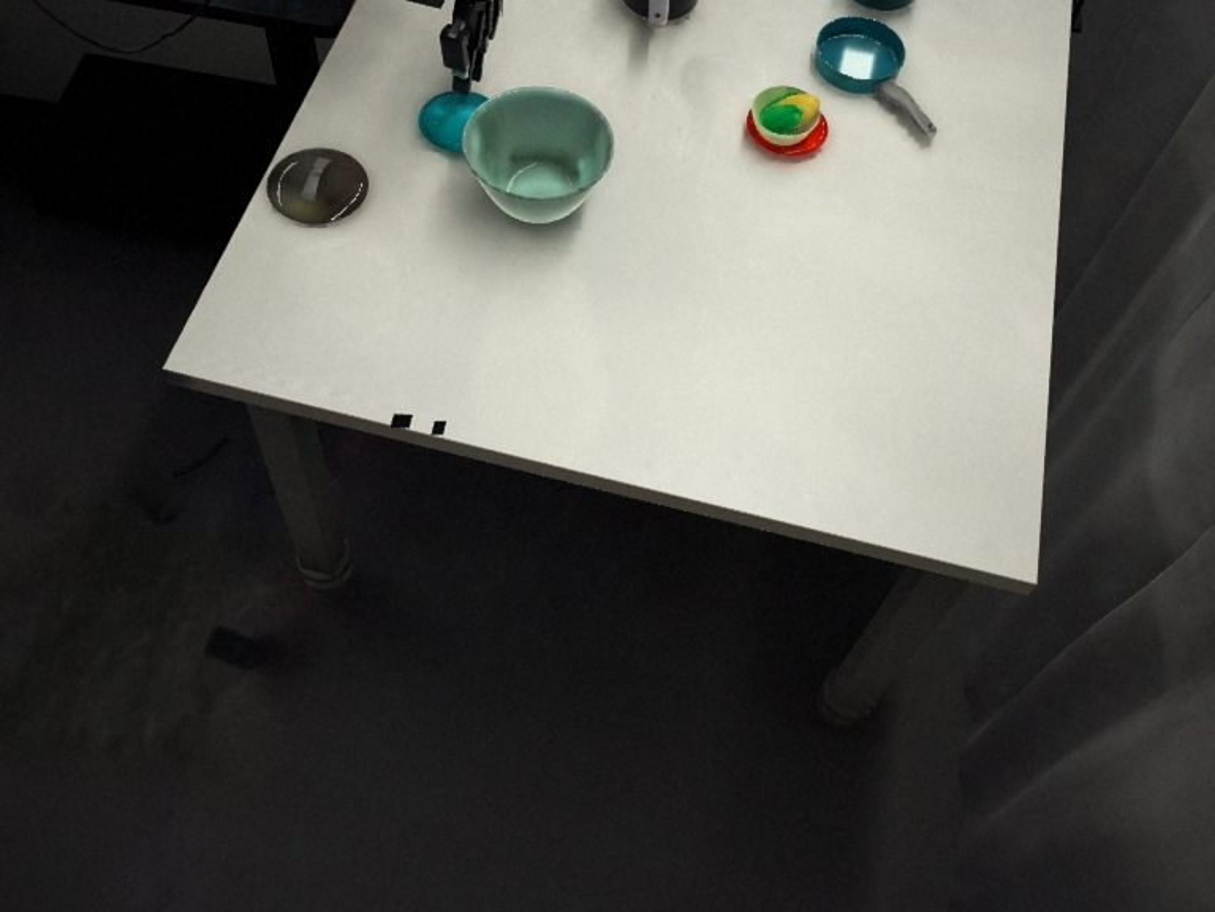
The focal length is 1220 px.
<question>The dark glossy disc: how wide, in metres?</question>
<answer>0.1 m.</answer>
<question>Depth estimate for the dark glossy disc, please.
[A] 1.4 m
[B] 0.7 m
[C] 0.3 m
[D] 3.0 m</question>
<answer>A</answer>
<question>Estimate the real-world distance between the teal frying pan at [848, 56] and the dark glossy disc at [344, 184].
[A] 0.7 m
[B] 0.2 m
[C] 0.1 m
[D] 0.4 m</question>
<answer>A</answer>
